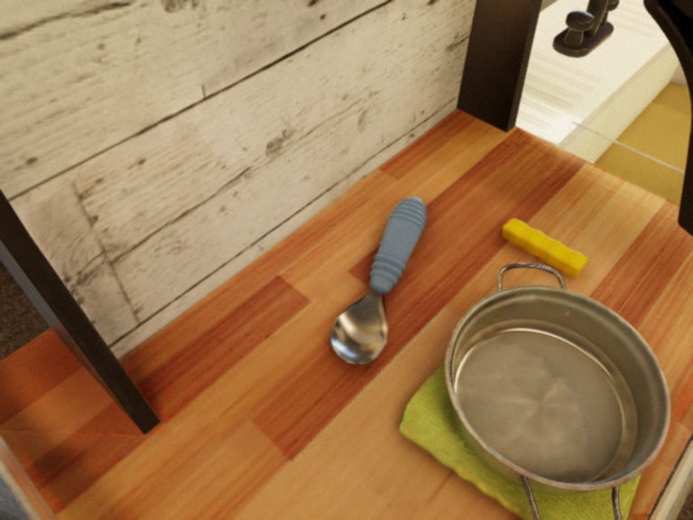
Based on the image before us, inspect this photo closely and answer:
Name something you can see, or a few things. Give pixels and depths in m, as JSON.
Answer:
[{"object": "yellow wavy stick", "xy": [544, 250], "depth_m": 0.333}, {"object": "silver metal pot", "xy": [551, 357], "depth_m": 0.283}, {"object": "spoon", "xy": [359, 345], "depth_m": 0.297}]

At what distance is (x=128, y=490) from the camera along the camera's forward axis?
250 millimetres

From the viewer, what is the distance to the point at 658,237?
1.159 ft

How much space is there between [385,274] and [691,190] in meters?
0.15

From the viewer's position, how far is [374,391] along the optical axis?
282 mm

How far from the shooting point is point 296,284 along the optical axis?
0.33 m

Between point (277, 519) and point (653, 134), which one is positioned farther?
point (653, 134)

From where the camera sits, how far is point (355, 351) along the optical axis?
292 mm

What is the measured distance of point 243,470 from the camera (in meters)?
0.26

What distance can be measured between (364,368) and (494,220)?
0.14 meters

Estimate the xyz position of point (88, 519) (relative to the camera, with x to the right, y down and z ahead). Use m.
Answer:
(-0.114, 0.115, 0.242)

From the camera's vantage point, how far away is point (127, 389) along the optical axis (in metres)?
0.24

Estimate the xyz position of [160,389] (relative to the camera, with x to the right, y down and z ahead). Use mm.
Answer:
(-96, 67, 282)

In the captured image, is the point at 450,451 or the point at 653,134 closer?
the point at 450,451

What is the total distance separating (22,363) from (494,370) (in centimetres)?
24.9

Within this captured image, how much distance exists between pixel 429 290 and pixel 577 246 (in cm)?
10.4

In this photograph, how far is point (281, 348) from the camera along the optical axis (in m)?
0.30

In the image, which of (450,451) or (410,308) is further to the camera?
(410,308)
